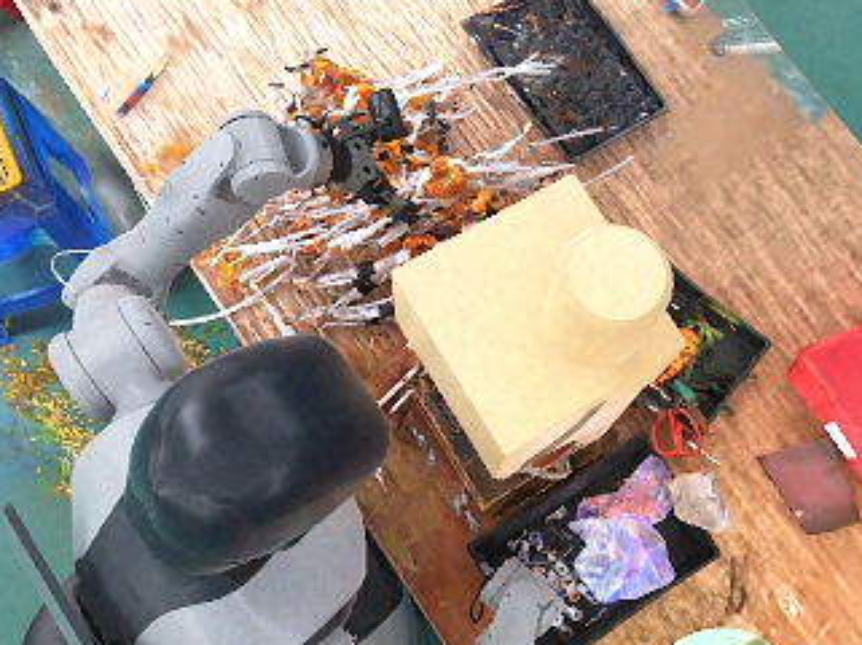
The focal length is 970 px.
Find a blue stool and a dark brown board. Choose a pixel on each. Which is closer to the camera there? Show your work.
Blue stool: pixel (52, 208), depth ≈ 197.4 cm
Dark brown board: pixel (828, 506), depth ≈ 172.4 cm
Depths: 172.4 < 197.4
Closer to the camera: dark brown board
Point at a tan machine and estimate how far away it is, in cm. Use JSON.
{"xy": [511, 323], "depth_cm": 112.7}
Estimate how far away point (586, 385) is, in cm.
111.8
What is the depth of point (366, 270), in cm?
168.1
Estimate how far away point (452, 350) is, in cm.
111.0
